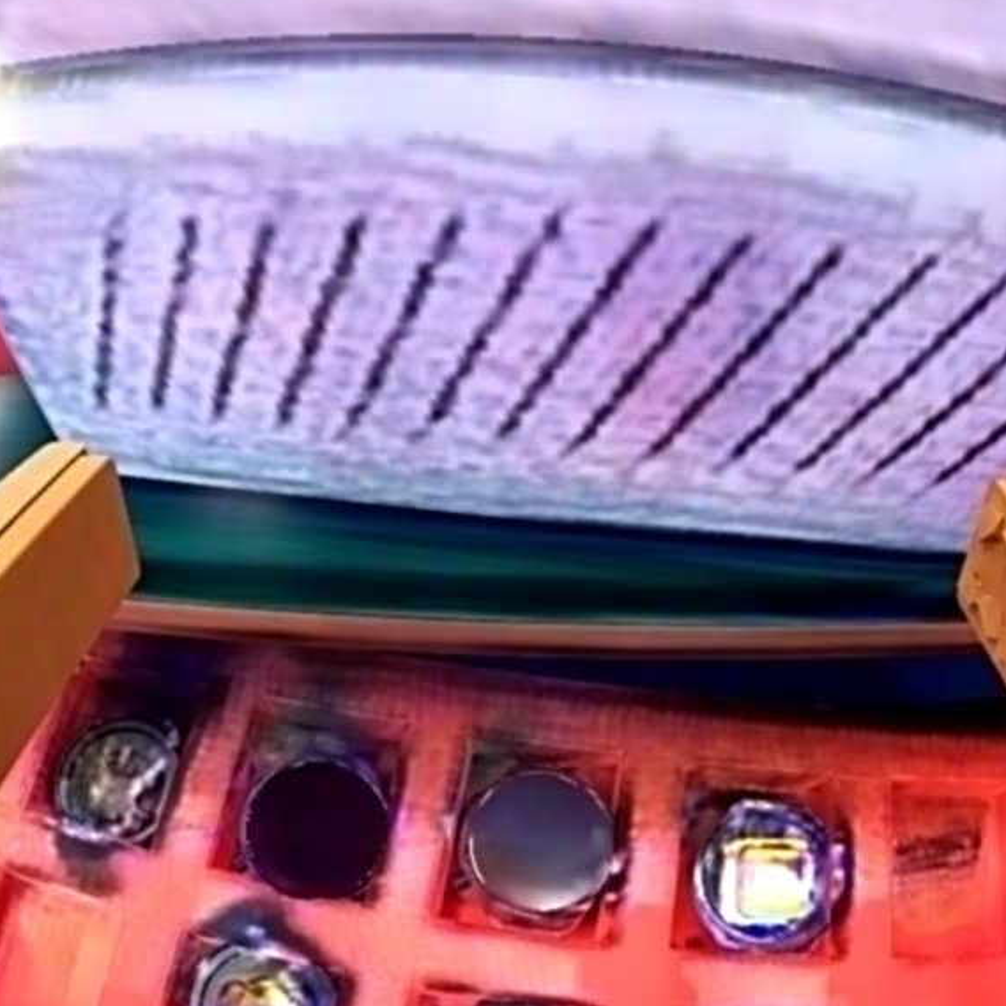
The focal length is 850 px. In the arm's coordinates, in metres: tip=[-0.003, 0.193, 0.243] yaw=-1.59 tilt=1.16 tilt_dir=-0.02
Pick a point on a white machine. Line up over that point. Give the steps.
White machine: at (331, 7)
Going straight down, the gripper lands at: (520, 922)
Error right in the image ~ -0.030 m
Error up in the image ~ 0.067 m
Image right, in the arm's axes = (cos(yaw), sin(yaw)) = (cos(-1.59), sin(-1.59)) = (-0.019, -1.000)
Image up, in the arm's axes = (-sin(yaw), cos(yaw)) = (1.000, -0.019)
Move = error right * image right + error up * image up = -0.030 * (-0.019, -1.000) + 0.067 * (1.000, -0.019) = (0.068, 0.029) m
Target = tip + move = (-0.003, 0.193) + (0.068, 0.029) = (0.065, 0.222) m
Length of the move = sqrt(0.068**2 + 0.029**2) = 0.074 m
Already lined up (within 0.02 m)? 0.074 >= 0.02, so no
